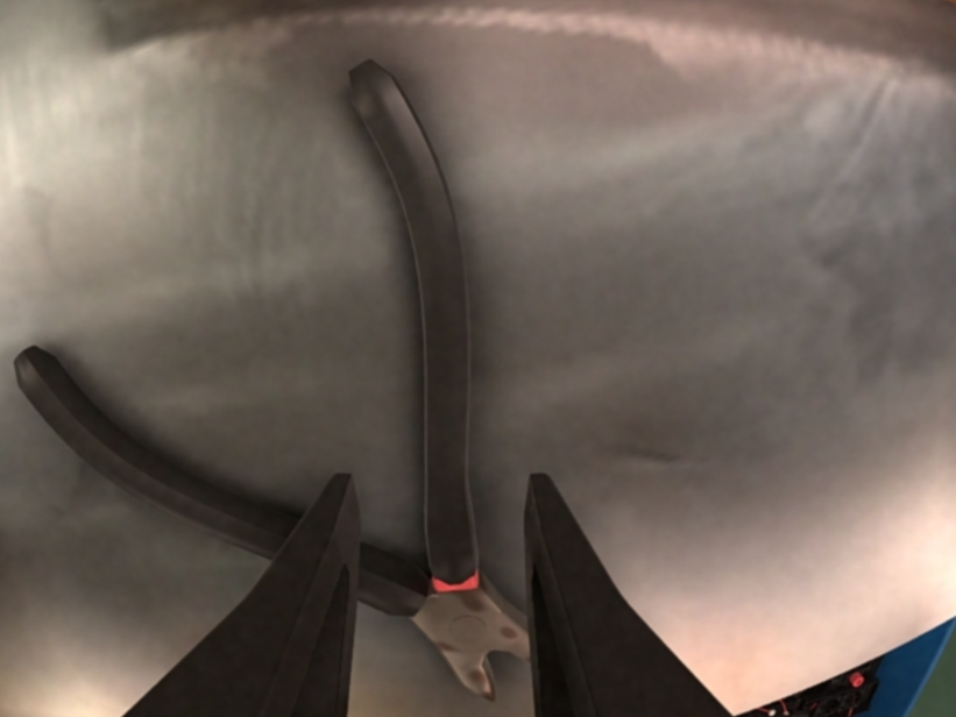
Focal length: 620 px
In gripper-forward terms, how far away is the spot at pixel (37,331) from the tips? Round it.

approx. 3 centimeters

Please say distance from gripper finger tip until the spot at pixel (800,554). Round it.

approx. 10 centimeters

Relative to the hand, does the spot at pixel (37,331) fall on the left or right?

left

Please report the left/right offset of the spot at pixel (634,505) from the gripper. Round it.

right by 4 centimeters

